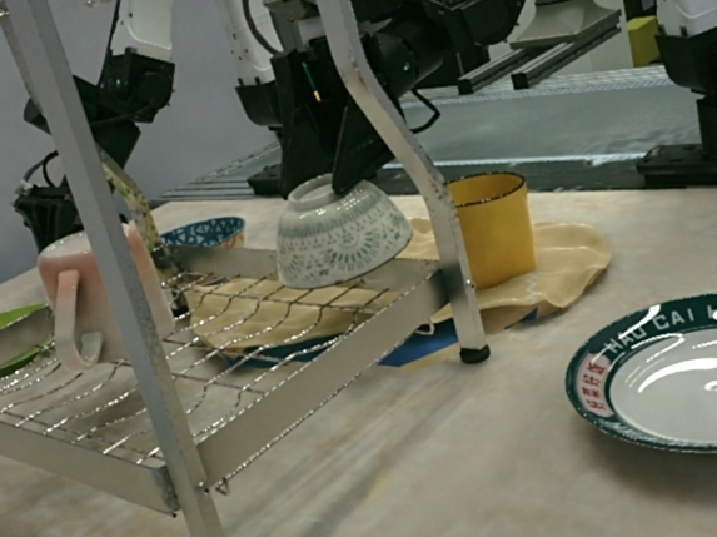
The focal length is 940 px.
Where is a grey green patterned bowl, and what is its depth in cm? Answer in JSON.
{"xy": [364, 234], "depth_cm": 72.2}
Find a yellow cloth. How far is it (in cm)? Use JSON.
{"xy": [559, 269], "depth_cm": 82.0}
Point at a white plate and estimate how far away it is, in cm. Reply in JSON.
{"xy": [705, 371], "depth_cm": 62.4}
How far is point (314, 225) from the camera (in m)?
0.719
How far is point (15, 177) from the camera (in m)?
1.300
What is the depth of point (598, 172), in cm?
110.3
